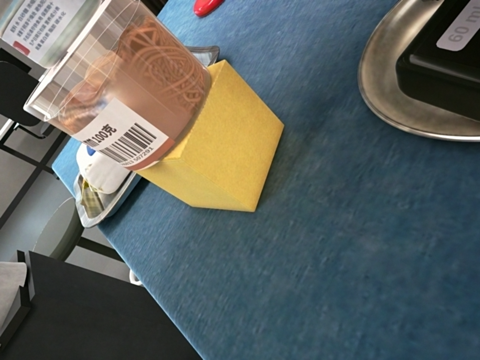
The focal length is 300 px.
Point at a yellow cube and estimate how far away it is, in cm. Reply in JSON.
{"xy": [215, 158], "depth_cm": 17.4}
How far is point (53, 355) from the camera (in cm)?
40.4
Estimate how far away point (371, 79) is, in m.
0.18
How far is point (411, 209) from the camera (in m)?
0.14
